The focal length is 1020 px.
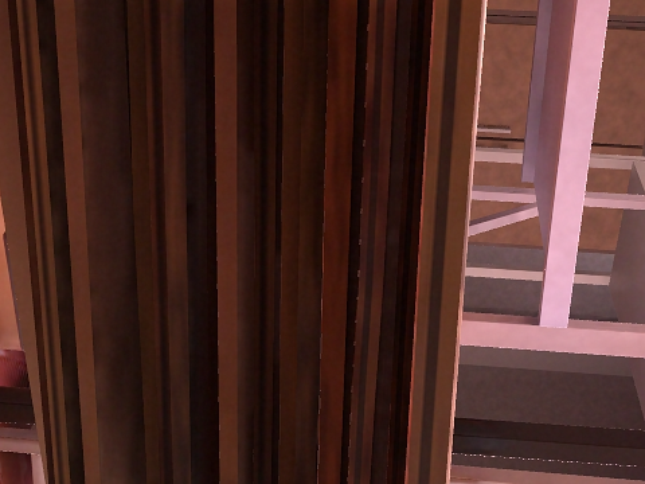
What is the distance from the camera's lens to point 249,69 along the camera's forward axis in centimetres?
12.1

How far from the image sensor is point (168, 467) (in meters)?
0.14

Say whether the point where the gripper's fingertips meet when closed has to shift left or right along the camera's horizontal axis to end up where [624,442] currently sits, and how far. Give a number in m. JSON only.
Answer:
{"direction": "right", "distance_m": 0.518}

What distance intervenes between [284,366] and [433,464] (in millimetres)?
67

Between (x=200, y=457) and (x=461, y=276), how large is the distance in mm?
88

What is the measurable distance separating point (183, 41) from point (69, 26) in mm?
22

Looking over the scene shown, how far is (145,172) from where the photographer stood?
0.15 meters

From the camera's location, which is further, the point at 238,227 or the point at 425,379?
the point at 238,227

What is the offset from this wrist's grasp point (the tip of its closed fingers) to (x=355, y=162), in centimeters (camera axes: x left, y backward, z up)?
(-1.1, -2.2, 1.4)

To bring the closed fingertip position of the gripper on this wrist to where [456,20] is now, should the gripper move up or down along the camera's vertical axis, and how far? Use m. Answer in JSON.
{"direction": "up", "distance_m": 0.018}

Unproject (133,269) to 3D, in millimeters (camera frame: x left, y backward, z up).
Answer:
(30, -166, -4)

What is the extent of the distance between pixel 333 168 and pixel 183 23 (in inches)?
1.08

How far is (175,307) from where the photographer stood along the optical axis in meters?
0.13

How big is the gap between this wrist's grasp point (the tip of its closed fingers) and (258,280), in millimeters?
46

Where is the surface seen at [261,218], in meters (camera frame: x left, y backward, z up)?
(0.008, -0.129, 0.003)

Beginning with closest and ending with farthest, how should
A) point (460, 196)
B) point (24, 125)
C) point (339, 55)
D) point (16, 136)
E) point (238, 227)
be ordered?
point (460, 196), point (339, 55), point (238, 227), point (24, 125), point (16, 136)

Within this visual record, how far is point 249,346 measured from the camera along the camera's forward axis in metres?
0.14

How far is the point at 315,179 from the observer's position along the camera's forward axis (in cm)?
11.7

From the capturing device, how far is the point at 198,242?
0.433 ft

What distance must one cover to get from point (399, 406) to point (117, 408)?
0.151 feet

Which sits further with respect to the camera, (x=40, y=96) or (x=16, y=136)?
(x=16, y=136)

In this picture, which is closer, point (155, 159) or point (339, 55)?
point (339, 55)

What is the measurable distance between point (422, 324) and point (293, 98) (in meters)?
0.06

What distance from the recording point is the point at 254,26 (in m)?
0.12

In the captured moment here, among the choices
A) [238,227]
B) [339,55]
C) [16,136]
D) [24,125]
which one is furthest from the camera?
[16,136]

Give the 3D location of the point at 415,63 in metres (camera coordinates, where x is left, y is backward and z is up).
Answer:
(-0.012, -0.128, 0.022)

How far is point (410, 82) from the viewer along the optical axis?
0.425 feet
